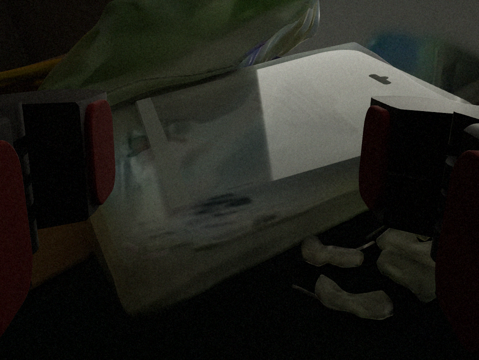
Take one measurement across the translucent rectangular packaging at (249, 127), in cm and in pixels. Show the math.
True size ≈ 19.0 cm
Opposite edges: (151, 156), (420, 79)
Size in the image = √((420 − 151)² + (156 − 79)²) = 280 px
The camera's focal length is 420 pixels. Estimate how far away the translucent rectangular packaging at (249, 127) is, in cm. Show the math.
Distance from the camera = focal length × true size ÷ size in the image = 420 × 19.0 ÷ 280 = 28.5 cm
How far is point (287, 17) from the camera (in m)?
0.454
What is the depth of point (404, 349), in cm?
17.2
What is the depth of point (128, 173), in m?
0.257
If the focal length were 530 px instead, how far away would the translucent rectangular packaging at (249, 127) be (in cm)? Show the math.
Distance from the camera = focal length × true size ÷ size in the image = 530 × 19.0 ÷ 280 = 36.0 cm
